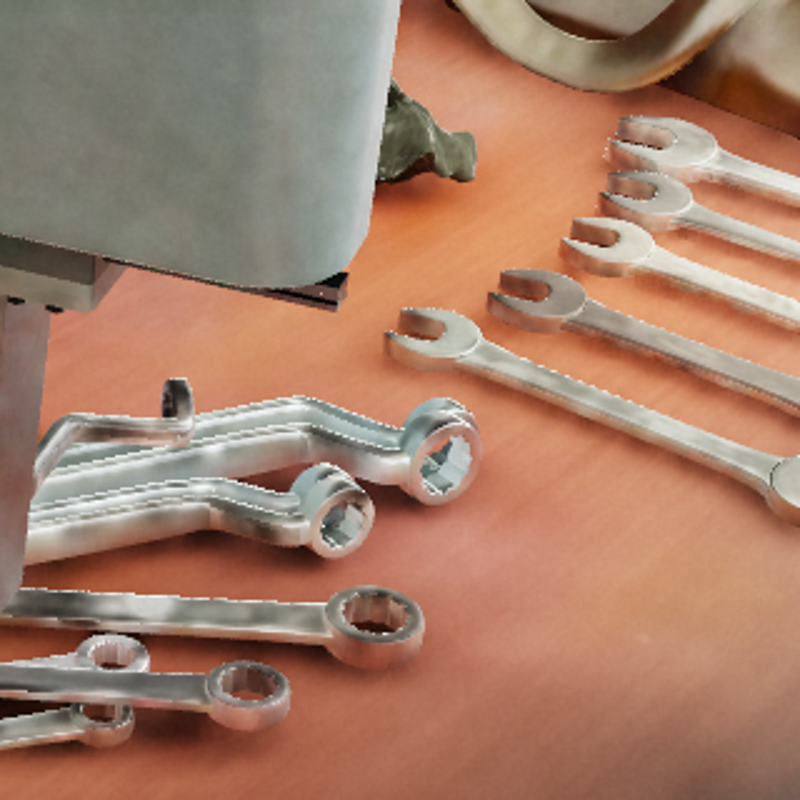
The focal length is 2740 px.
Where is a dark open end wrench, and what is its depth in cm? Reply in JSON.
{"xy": [563, 293], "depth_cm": 81.4}
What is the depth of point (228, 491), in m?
0.698
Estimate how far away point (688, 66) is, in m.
0.954
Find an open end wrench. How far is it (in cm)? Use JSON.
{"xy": [633, 241], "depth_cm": 84.8}
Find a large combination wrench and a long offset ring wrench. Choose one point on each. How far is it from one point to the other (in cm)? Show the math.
Large combination wrench: pixel (351, 601), depth ≈ 66.6 cm
Long offset ring wrench: pixel (328, 448), depth ≈ 71.4 cm
Difference across the image ≈ 3.6 cm
Depth difference = 71.4 − 66.6 = 4.8 cm
Total distance = √(difference across the image² + depth difference²) = √(3.6² + 4.8²) = 6.0 cm
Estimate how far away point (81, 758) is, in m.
0.619
